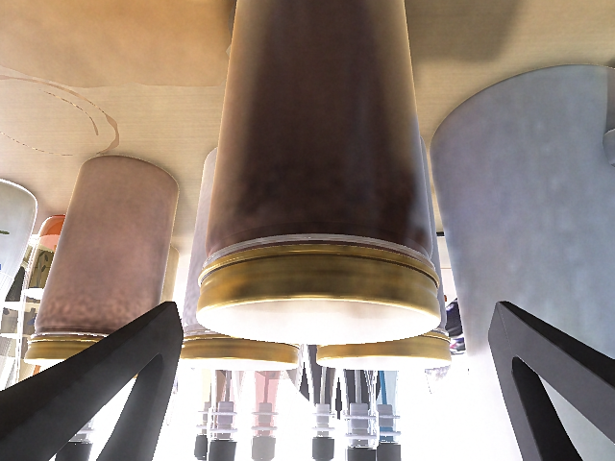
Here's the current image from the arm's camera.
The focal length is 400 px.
end effector tip to the clear pump bottle near (363, 436) distance ... 29.2 centimetres
the pinkish brown jar near (121, 259) from gripper fingertips ... 25.1 centimetres
camera range to the point at (176, 46) ... 24.3 centimetres
L/R of the point at (74, 299) w.r.t. gripper ... left
